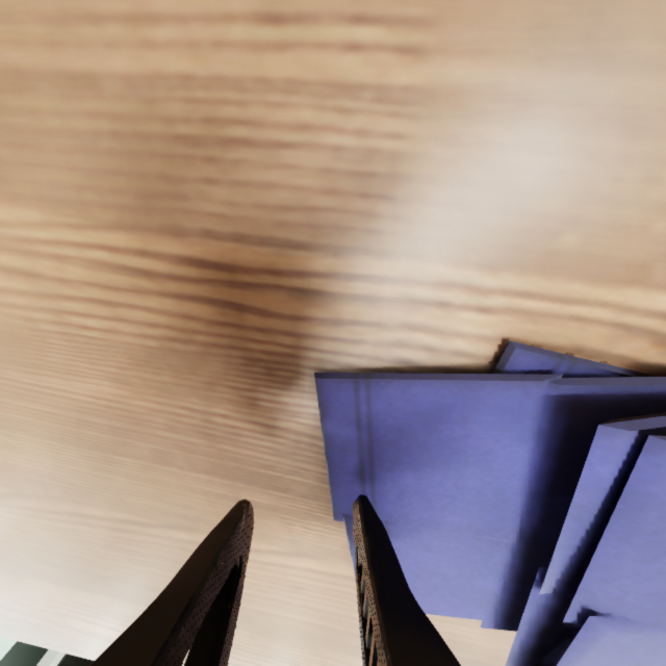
From where the picture was taken, the surface at [646, 648] is about 0.078 m away.
From where the picture was taken, the surface at [572, 290] is about 0.071 m away.
From where the picture was taken, the surface at [575, 315] is about 0.073 m away.
From where the picture was taken, the surface at [86, 464] is about 0.131 m away.
